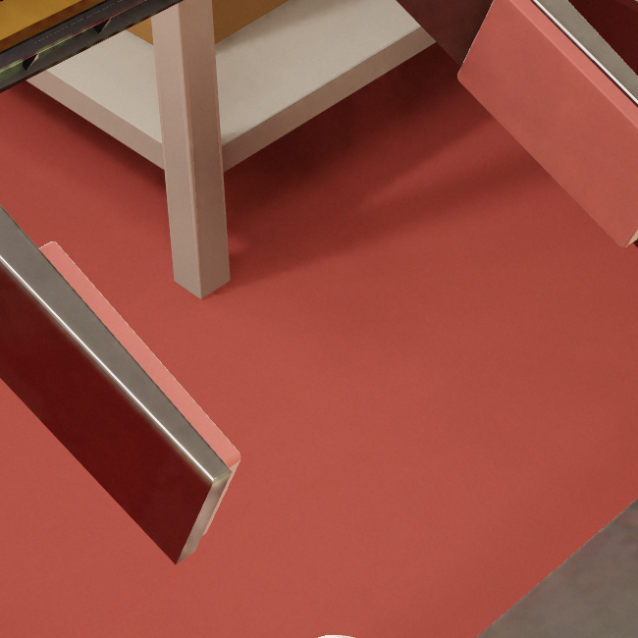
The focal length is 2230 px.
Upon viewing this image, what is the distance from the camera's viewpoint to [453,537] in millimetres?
1438

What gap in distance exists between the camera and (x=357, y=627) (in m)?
1.384

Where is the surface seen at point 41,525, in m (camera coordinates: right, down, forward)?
(-0.181, 0.135, 1.454)

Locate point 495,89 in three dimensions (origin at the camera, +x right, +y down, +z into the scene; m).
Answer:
(0.029, -0.038, 0.370)

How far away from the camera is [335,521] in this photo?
1.450m

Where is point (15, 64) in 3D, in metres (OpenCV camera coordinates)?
(-0.048, -0.040, 0.349)

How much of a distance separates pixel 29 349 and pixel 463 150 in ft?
4.725

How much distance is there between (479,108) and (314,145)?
5.48 inches

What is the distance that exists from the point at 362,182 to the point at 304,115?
108mm

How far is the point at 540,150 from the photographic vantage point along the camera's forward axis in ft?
1.209

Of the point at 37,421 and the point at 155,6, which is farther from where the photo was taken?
the point at 37,421

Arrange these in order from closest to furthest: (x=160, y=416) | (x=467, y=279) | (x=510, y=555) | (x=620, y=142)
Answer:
(x=160, y=416), (x=620, y=142), (x=510, y=555), (x=467, y=279)

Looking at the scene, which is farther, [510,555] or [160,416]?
[510,555]

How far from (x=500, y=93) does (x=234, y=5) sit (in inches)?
51.23

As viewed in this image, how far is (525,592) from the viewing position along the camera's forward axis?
1.402m

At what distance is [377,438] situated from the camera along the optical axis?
1506 mm

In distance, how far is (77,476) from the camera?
1.486 metres

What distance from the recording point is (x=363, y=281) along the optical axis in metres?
1.625

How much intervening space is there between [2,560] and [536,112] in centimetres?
111.0

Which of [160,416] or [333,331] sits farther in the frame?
[333,331]

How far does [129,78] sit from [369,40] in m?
0.182

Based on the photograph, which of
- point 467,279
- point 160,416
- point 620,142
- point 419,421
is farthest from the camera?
point 467,279

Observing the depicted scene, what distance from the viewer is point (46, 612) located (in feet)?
4.589
